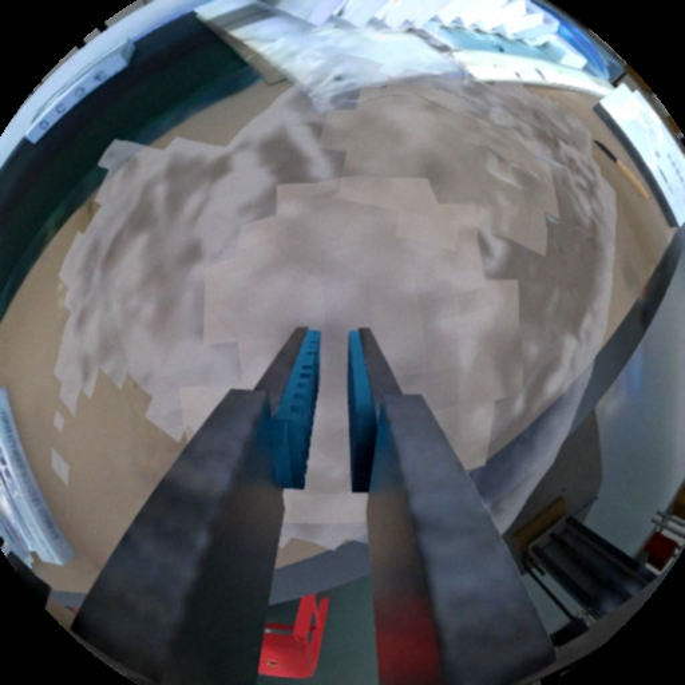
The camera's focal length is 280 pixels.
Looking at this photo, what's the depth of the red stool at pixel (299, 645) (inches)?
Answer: Roughly 17.3 in.
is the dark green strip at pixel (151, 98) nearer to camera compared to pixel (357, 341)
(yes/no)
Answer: no
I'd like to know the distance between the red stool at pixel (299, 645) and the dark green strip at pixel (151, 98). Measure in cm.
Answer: Roughly 118.1 cm.
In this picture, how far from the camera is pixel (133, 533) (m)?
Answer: Somewhere near 0.013 m.
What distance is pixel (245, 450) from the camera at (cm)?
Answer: It's 2.6 cm away.
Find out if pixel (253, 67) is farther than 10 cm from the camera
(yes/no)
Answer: yes
